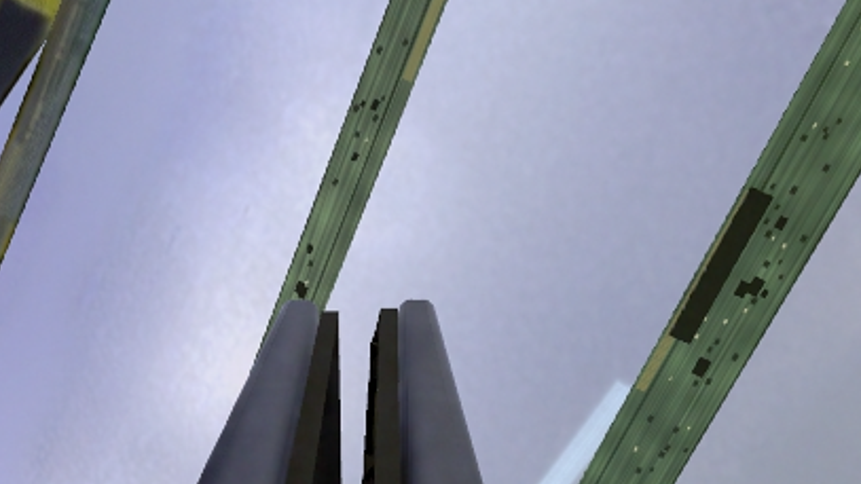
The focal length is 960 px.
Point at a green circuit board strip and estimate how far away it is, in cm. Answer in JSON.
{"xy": [817, 161], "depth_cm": 20.1}
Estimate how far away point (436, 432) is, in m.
0.078
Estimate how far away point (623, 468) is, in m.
0.231
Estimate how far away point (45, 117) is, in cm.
24.6
